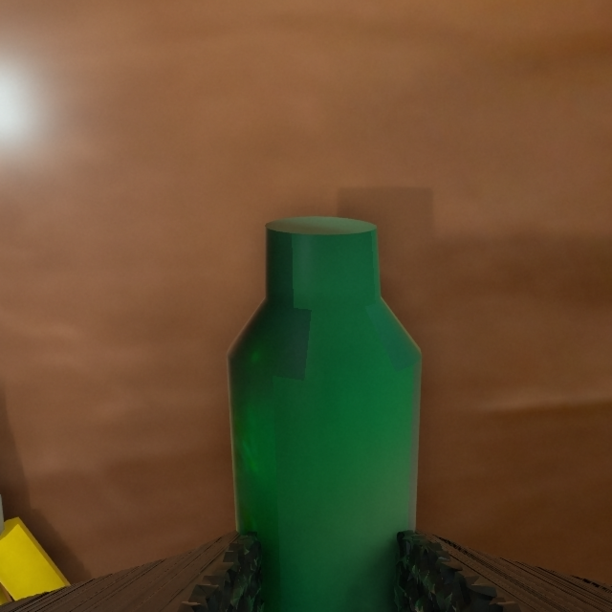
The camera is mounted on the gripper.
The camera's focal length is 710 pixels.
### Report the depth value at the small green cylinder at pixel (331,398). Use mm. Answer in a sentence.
From the lens, the small green cylinder at pixel (331,398) is about 91 millimetres away.

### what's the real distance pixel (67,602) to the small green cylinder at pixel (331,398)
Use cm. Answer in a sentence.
The small green cylinder at pixel (331,398) lies at a distance from pixel (67,602) of about 4.2 centimetres.

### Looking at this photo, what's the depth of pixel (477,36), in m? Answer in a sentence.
The distance between the lens and pixel (477,36) is 0.110 metres.

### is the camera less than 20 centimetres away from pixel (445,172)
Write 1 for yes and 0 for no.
1

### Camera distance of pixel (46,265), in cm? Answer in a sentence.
From the viewpoint of this photo, pixel (46,265) is 12.2 centimetres away.

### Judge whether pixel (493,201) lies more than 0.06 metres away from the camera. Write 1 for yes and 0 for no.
1

